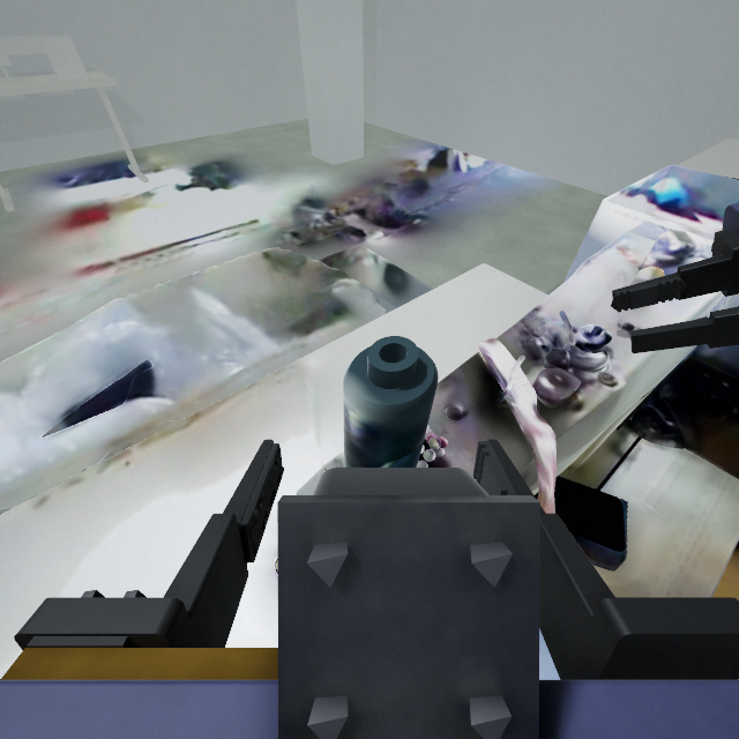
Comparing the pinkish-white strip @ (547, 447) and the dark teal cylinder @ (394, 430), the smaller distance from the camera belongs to the dark teal cylinder.
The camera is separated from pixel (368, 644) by 0.036m.
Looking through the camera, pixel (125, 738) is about 0.044m away.
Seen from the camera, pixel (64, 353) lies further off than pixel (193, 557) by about 0.598m.
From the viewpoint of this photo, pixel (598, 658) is 0.065m away.
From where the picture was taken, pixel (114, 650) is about 0.058m away.
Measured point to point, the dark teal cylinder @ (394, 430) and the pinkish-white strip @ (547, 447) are 0.122m apart.
